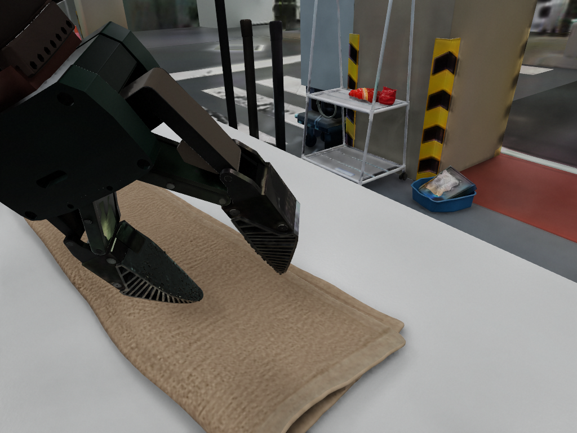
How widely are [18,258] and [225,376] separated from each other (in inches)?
12.00

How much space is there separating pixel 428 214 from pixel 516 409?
6.229 ft

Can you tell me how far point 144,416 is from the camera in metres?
0.268

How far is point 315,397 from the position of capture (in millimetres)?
254

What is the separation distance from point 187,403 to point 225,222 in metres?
0.254

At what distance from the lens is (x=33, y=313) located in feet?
1.180

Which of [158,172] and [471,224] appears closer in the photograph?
[158,172]

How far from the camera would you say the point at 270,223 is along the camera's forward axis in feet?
0.679

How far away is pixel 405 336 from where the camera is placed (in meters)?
0.321

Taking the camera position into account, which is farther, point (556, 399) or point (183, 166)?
point (556, 399)

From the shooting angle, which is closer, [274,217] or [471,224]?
[274,217]

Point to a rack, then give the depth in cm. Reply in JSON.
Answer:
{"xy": [364, 160], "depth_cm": 215.3}

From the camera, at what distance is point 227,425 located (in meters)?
0.243

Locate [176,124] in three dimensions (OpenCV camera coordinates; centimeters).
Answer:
(-4.7, -3.9, 16.7)

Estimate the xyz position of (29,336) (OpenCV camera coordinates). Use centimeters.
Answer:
(-21.8, 10.1, 33.5)

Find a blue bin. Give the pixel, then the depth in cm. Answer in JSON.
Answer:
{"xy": [433, 200], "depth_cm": 203.8}

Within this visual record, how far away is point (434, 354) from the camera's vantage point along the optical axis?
11.99 inches

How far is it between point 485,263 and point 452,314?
0.092 metres

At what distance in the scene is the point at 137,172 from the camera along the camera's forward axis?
16.5 cm
